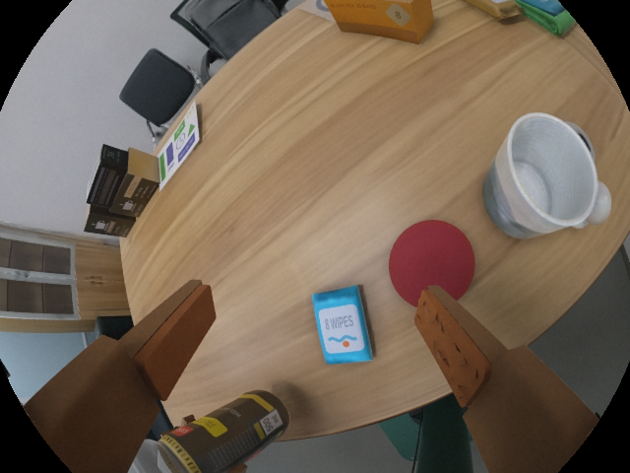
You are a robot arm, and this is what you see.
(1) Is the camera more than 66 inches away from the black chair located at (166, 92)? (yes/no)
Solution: No.
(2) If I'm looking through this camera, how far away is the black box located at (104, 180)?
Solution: 14.7 inches.
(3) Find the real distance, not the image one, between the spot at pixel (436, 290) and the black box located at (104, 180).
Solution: 24.6 inches.
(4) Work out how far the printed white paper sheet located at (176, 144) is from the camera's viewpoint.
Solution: 18.5 inches.
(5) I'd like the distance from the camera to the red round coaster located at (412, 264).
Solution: 8.8 inches.
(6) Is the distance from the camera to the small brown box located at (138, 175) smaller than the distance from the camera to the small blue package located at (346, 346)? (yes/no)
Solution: No.
